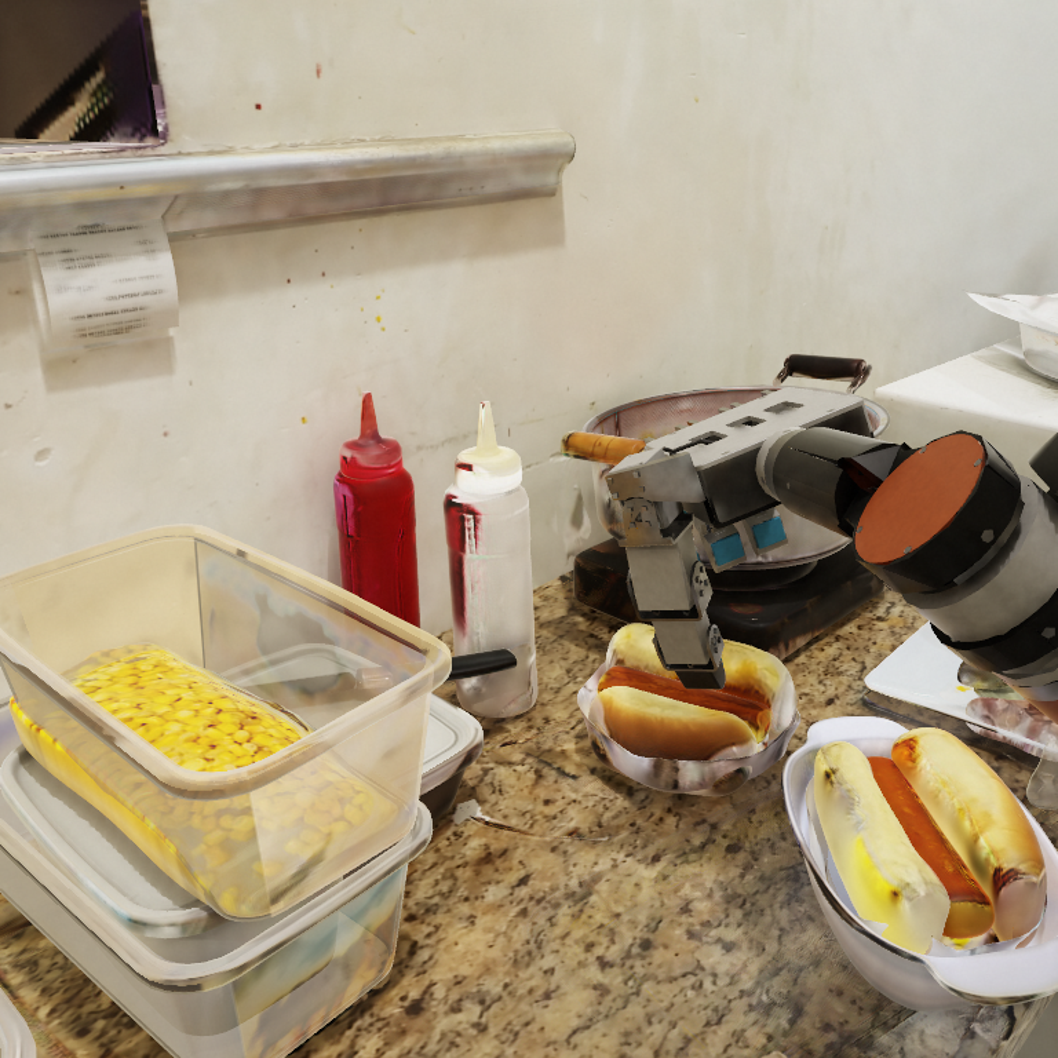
What width must the gripper clear to close on the paper receipt at pixel (109, 267)? Answer in centimeters.
Answer: 8.1 centimeters.
